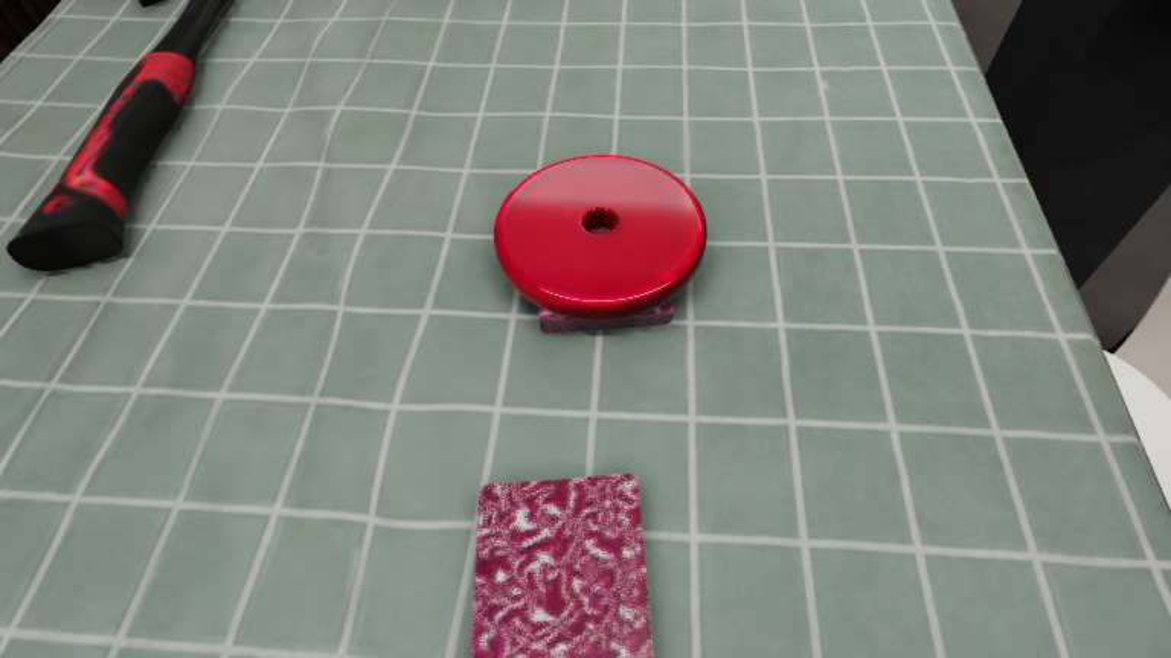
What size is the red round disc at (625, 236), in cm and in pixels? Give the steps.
Real size ≈ 9.4 cm
Opposite edges: (494, 236), (707, 236)
Apparent size = 707 − 494 = 213 px
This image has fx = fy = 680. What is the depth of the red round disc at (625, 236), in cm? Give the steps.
Distance = focal length × real size ÷ apparent size = 680 × 9.4 ÷ 213 = 30.0 cm
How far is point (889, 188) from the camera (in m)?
0.342
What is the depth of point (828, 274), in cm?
31.1
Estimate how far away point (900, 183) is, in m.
0.344
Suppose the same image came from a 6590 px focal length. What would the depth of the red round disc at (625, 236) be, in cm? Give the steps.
Distance = focal length × real size ÷ apparent size = 6590 × 9.4 ÷ 213 = 290.8 cm
